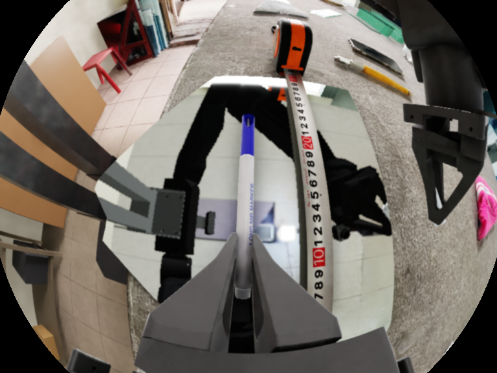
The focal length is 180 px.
Image vertical correction to aim the jaws at the glass cutter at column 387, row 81 ... up
the glass cutter depth along approach from the jaw tips (metres) ... 0.19
required lateral move for the glass cutter ... right
